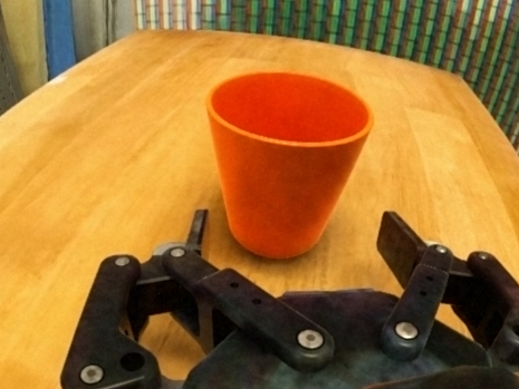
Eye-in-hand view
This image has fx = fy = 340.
Please, the length of the orange cup? Round it. Approximately 10 centimeters.
What's the grasp width for the orange cup? Round it. I'd estimate 7 centimeters.
